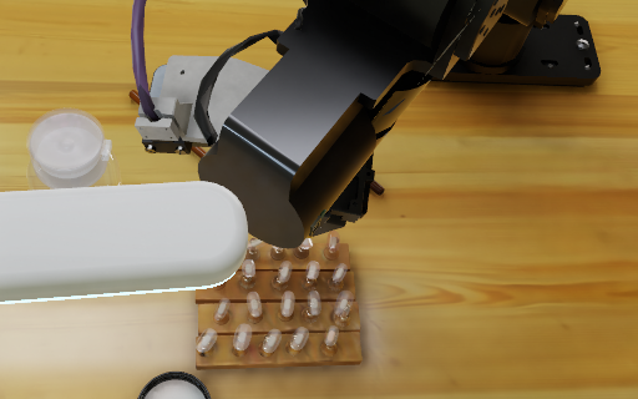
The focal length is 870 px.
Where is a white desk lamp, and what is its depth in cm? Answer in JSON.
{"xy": [211, 231], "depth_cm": 25.4}
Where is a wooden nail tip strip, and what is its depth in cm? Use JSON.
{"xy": [325, 352], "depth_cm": 58.6}
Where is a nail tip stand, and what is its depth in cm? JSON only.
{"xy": [285, 269], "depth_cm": 58.9}
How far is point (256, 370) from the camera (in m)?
0.59
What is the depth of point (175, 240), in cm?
25.2
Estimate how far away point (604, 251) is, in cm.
66.8
